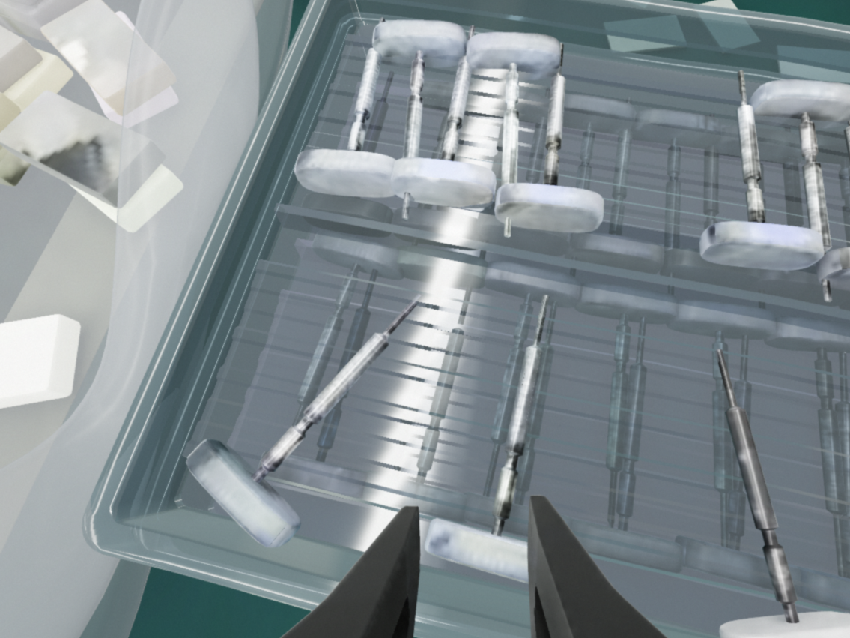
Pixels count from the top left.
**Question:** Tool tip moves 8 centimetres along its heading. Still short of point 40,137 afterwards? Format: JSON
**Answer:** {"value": true}

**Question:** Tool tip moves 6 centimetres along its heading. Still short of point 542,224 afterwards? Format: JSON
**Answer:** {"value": true}

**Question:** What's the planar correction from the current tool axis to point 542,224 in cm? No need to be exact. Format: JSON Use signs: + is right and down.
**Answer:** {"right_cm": 2, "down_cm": -4}

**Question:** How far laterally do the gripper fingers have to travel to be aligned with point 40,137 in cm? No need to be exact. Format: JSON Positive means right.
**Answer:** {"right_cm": -18}

